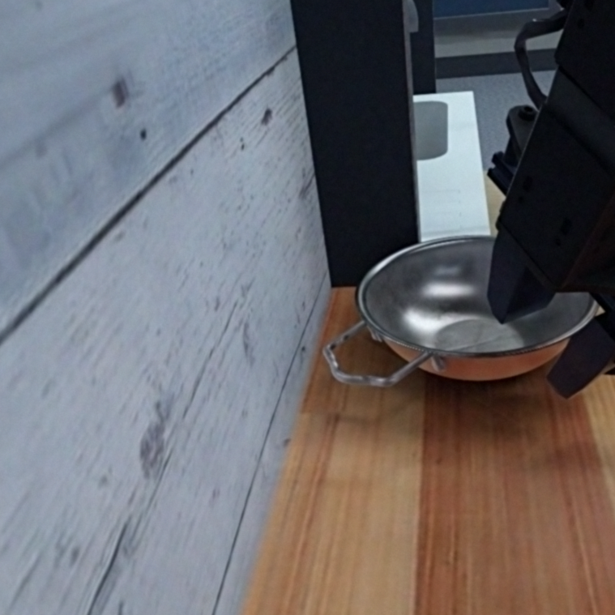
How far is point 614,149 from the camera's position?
0.135m

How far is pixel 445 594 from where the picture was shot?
0.598 feet

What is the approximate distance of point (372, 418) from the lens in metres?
0.252

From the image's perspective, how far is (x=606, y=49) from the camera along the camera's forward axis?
0.128 metres

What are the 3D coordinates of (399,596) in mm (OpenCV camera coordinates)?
(26, 82, 184)

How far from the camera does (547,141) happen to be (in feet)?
0.495

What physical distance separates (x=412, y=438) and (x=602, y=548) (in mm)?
75

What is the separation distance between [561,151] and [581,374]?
0.081m

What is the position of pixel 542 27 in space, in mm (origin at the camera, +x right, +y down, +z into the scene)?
(56, -66, 157)

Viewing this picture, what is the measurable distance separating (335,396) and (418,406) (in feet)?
0.113

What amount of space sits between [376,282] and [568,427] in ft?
0.334

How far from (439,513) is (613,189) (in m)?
0.117

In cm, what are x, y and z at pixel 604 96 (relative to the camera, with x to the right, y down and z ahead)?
(6.0, -4.2, 13.1)

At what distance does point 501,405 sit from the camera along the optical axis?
247mm

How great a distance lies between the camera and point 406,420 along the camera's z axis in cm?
24.9

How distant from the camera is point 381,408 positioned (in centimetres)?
25.7

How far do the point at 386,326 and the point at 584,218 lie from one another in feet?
0.466

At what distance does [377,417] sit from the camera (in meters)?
0.252
